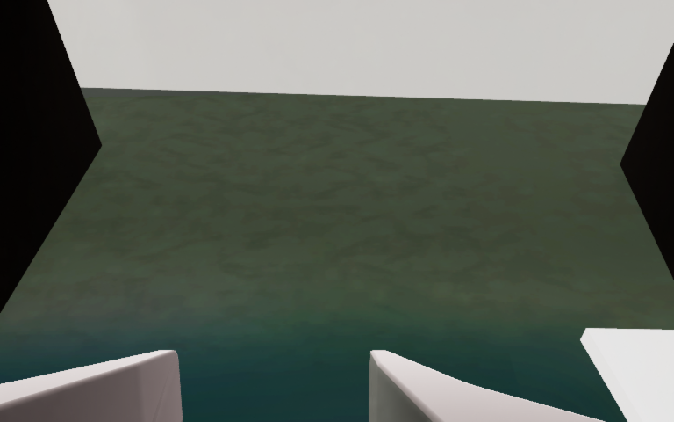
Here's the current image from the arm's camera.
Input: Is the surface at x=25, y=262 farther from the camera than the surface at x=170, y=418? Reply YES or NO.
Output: YES
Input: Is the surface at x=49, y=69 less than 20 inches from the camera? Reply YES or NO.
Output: NO
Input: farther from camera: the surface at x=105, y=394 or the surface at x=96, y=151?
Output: the surface at x=96, y=151
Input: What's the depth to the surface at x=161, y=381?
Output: about 3.1 inches
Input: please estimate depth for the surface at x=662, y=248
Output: about 36.8 inches
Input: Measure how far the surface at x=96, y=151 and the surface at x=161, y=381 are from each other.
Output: about 46.0 inches
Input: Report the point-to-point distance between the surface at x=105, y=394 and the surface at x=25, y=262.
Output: about 39.0 inches
